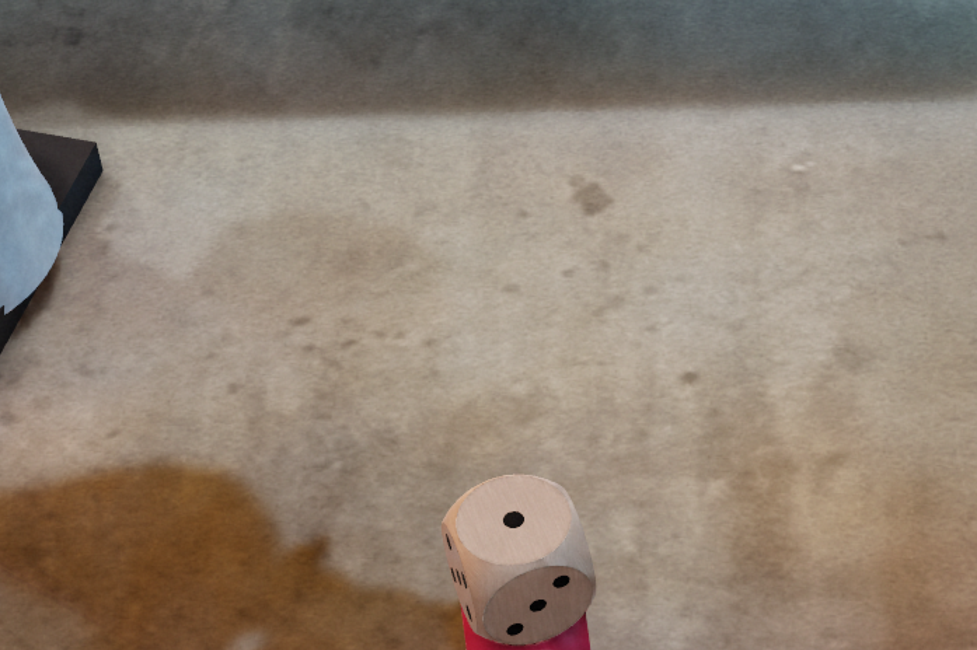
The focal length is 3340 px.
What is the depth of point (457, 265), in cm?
168.2
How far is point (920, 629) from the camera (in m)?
1.50
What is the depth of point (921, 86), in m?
1.74
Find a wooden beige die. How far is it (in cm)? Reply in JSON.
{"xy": [510, 538], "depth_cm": 130.3}
